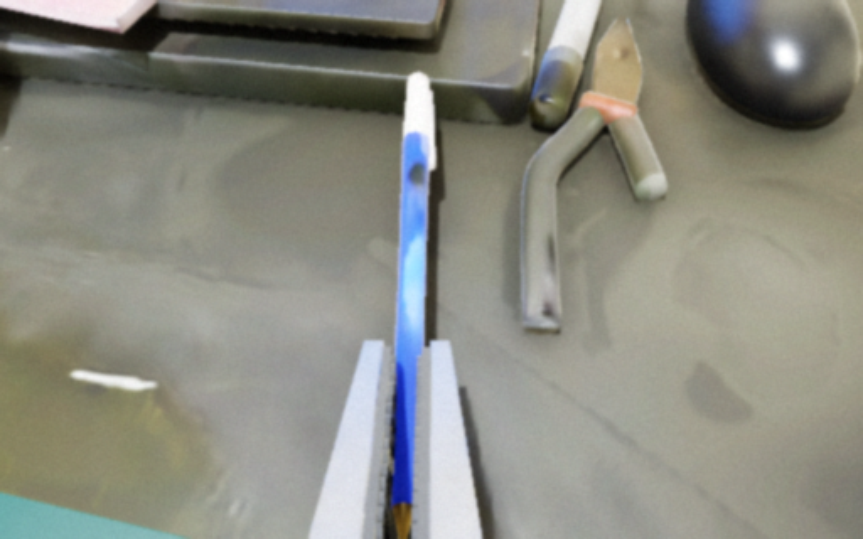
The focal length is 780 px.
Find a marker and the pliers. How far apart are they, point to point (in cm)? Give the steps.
Marker: at (568, 29), depth ≈ 30.2 cm
Pliers: at (558, 150), depth ≈ 26.4 cm
Offset across the image ≈ 5.3 cm
Depth offset = 30.2 - 26.4 = 3.8 cm
Straight-line distance = √(offset across the image² + depth offset²) = √(5.3² + 3.8²) = 6.5 cm
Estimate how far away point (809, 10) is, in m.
0.277
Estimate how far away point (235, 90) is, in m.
0.297
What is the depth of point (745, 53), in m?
0.280
